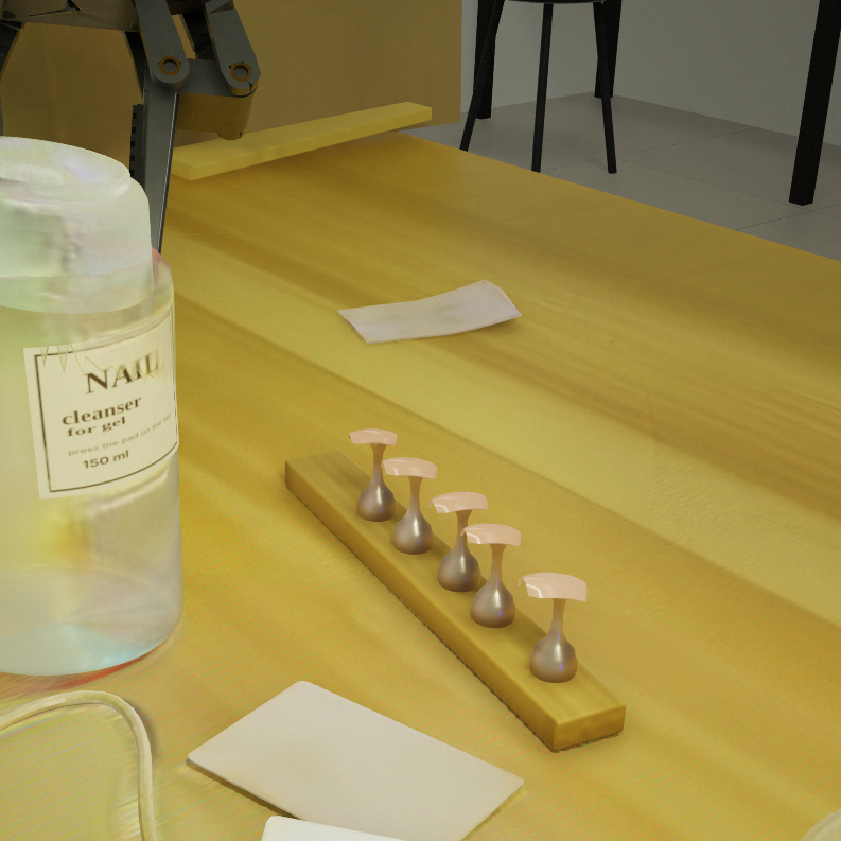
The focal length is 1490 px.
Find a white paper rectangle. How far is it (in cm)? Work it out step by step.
Location: (436, 311)
Endpoints: (355, 330), (509, 298)
Apparent size = √((509 - 355)² + (330 - 298)²) = 157 px
True size ≈ 6.1 cm
Depth = focal length × true size / apparent size = 1490 × 6.1 / 157 = 57.9 cm
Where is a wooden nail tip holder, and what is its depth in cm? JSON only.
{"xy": [510, 651], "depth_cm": 33.6}
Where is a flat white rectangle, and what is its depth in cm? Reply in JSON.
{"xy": [296, 739], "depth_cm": 31.5}
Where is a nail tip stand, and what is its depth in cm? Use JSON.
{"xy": [552, 665], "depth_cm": 32.3}
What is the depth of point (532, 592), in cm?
31.3
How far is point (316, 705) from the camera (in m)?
0.326
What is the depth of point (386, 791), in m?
0.300
